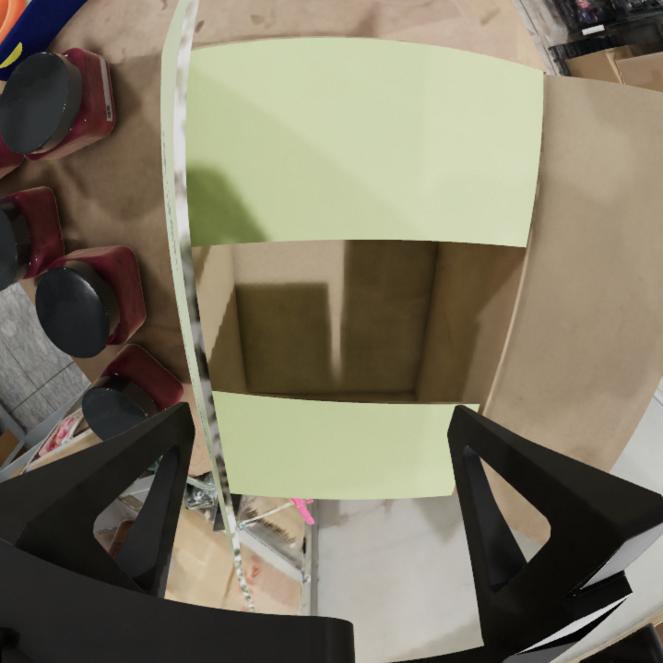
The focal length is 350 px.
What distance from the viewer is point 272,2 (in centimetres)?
19.2

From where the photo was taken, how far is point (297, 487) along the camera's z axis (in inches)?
9.21

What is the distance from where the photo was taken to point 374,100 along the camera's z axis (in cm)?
12.6

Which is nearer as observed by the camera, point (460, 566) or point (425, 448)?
point (425, 448)

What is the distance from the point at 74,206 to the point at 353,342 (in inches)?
12.12

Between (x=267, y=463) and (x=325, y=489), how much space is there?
47 mm

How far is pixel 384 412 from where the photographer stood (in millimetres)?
200

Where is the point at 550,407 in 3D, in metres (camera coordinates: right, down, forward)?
(0.126, 0.043, 0.170)

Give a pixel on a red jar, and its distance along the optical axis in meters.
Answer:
[44, 206], 0.235 meters

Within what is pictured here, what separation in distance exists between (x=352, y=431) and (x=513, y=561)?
0.14 metres

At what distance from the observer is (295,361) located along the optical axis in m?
0.34

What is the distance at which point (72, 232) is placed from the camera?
0.886ft

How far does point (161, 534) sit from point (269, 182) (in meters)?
0.14

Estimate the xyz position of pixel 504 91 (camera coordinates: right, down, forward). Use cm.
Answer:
(8.1, -11.1, 12.2)

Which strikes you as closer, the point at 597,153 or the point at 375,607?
the point at 597,153

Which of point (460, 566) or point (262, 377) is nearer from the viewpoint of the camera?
point (262, 377)

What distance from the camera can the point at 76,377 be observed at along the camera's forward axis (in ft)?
4.82

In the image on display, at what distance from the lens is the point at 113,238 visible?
277mm
